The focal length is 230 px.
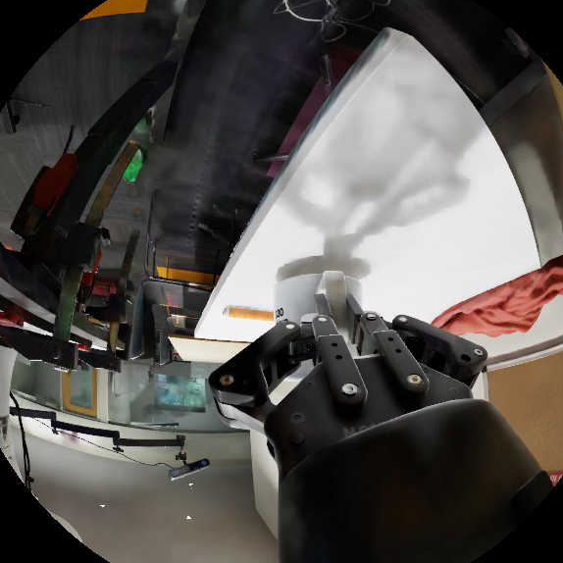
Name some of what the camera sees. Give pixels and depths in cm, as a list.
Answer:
- orange marker [230, 311]: 33.7 cm
- red cloth [519, 298]: 25.5 cm

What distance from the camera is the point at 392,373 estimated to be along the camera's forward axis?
0.077 meters

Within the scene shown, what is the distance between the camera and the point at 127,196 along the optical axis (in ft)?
3.285

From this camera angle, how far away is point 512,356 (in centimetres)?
42.3

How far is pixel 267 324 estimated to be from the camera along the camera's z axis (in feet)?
1.559

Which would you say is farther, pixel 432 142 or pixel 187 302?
pixel 187 302

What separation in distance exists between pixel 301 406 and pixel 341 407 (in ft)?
0.047

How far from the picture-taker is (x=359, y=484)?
29 mm

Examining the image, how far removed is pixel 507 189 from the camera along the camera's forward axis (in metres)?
0.100

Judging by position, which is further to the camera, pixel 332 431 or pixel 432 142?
pixel 432 142

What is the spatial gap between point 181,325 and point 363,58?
6.808 feet

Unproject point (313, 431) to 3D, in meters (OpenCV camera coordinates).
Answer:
(0.010, 0.047, 0.061)

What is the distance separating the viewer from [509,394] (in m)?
0.391

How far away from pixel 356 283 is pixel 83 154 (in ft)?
1.387

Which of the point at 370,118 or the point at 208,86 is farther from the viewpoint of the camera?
the point at 208,86

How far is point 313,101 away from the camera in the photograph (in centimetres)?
63.0

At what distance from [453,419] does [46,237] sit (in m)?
0.274

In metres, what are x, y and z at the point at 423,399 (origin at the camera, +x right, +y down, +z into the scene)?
(0.052, 0.044, 0.066)
